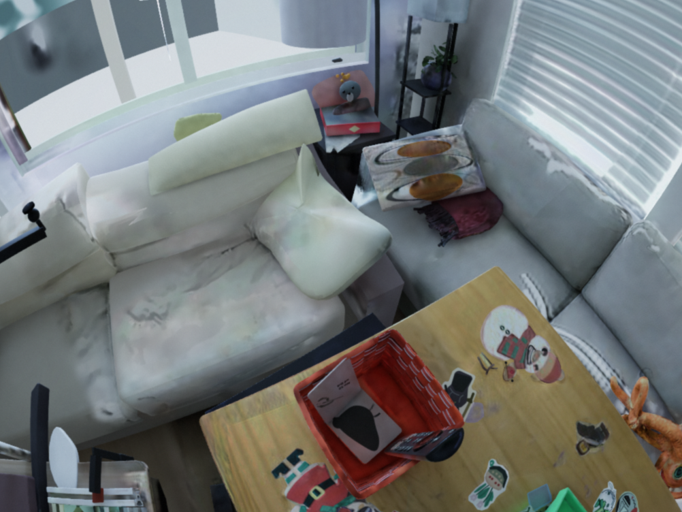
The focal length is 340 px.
Estimate the camera's range to the pale green pillow seen at (296, 114). I need it in mm. Number only.
1221

Camera distance of the patterned cushion seen at (408, 171) (mm)? Number only.
1254

Give the depth of the potted plant seen at (433, 70) relative to the camera. I need it in mm. Number only.
1544

From where this photo was taken, how far away is the lamp seen at (448, 13) (mm)? Number only.
1244

Along the camera's optical axis, how much farther is pixel (496, 276) than pixel (595, 430) (mm)? Number only.
172

